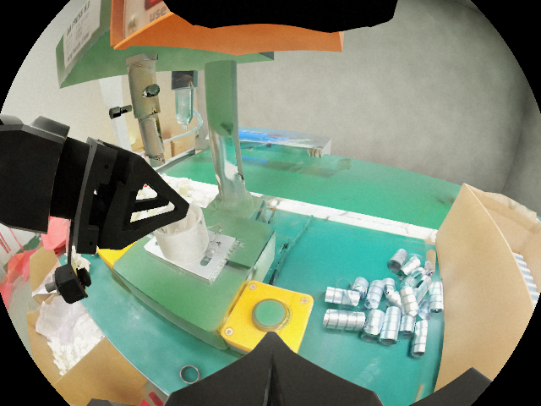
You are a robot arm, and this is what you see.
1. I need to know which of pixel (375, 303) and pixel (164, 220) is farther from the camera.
pixel (375, 303)
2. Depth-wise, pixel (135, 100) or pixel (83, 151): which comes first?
pixel (83, 151)
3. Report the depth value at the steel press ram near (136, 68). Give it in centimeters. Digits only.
9.5
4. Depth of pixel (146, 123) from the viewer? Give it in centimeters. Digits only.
12.2
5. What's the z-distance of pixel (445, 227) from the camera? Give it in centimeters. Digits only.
25.4
